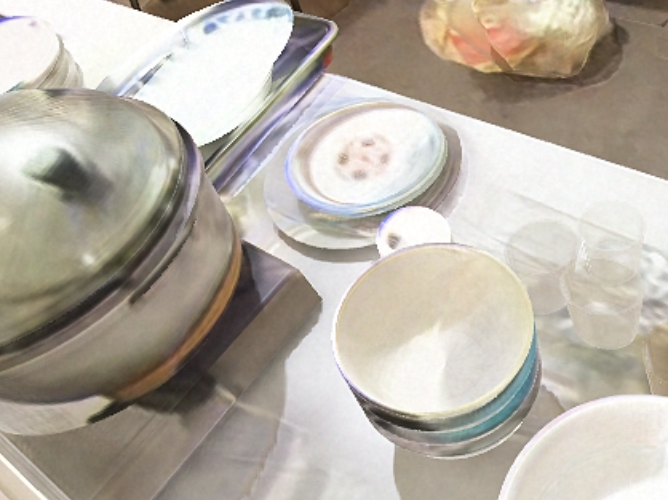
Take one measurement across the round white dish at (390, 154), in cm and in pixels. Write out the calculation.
Actual size ≈ 18.3 cm
Opposite edges: (287, 183), (440, 132)
Size in pixels = √((440 - 287)² + (183 - 132)²) = 161 px
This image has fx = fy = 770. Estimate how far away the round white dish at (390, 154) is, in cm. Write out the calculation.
Depth = focal length × actual size / size in pixels = 770 × 18.3 / 161 = 87.5 cm
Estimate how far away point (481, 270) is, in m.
0.64
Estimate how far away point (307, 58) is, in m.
1.03
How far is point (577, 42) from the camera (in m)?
1.89
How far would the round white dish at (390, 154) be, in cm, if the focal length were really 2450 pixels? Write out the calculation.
Depth = focal length × actual size / size in pixels = 2450 × 18.3 / 161 = 278.5 cm
